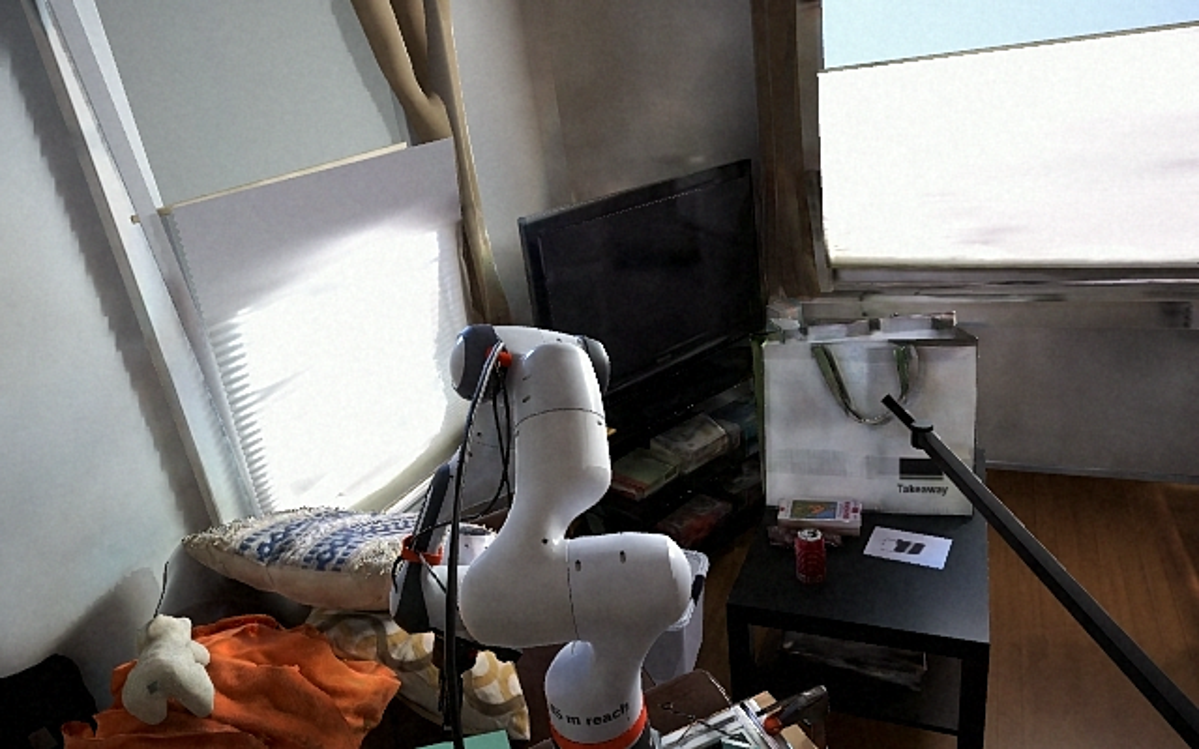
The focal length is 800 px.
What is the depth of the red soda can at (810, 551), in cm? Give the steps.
Physical span ≈ 13.5 cm
Opposite edges: (810, 528), (810, 586)
Span in the image = 586 - 528 = 58 px
Distance from the camera = focal length * physical span / span in the image = 800 * 13.5 / 58 = 186.2 cm
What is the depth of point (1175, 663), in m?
2.093
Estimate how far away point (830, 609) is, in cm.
179.0
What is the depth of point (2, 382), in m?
1.471
